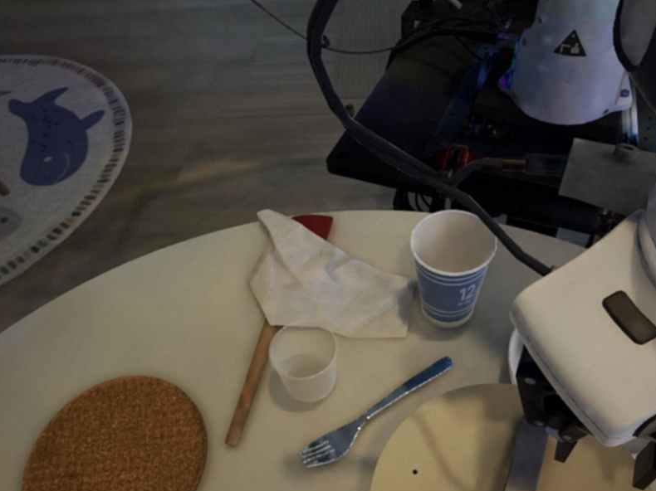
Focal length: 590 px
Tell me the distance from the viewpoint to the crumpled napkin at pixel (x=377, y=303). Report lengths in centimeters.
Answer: 68.4
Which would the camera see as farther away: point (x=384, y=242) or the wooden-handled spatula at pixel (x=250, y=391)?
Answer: point (x=384, y=242)
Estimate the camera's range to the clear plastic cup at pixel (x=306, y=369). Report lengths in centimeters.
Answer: 64.1
